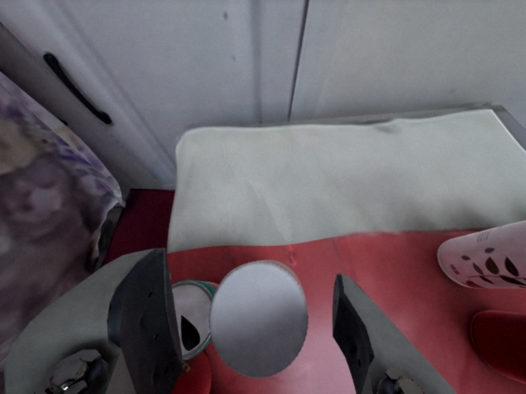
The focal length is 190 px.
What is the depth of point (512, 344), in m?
0.195
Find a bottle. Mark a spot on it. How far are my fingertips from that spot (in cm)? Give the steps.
Where the fingertips would meet: at (257, 275), depth ≈ 9.2 cm
Bottle: at (503, 260), depth ≈ 19.8 cm
Forward = object depth - fingertip depth = 19.8 - 9.2 = 10.6 cm
Right of the fingertips ≈ 25.4 cm
Down from the fingertips ≈ 2.9 cm
Distance = √(forward² + right² + down²) = √(10.6² + 25.4² + 2.9²) = 27.7 cm
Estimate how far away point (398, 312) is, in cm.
25.0
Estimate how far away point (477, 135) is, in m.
0.384
